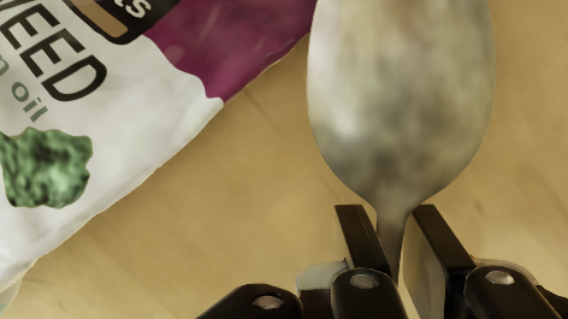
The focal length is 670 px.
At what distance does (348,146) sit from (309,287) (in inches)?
1.28

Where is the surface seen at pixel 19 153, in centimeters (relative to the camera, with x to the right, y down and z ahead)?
(-6.5, -0.1, 16.2)

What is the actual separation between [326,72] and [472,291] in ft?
0.180

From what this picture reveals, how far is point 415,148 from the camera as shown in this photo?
14.6 cm

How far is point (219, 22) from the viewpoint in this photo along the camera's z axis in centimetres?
16.4

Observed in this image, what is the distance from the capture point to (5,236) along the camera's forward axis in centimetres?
16.7

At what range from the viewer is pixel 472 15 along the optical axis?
0.482 feet

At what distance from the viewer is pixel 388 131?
5.71 inches

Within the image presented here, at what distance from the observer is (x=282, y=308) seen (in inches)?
4.53

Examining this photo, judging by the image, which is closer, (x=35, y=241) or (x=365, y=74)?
(x=365, y=74)

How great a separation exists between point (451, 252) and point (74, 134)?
0.093 meters

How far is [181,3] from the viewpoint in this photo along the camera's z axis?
0.159 metres

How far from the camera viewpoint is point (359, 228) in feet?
0.501

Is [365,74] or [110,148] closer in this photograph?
[365,74]

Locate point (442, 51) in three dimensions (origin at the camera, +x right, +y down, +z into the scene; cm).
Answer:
(3.3, -2.3, 14.4)

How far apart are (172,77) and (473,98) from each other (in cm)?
6.9

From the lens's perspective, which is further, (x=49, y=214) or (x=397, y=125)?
(x=49, y=214)

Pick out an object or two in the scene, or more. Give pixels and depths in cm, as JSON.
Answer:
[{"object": "spoon", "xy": [420, 41], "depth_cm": 14.4}]
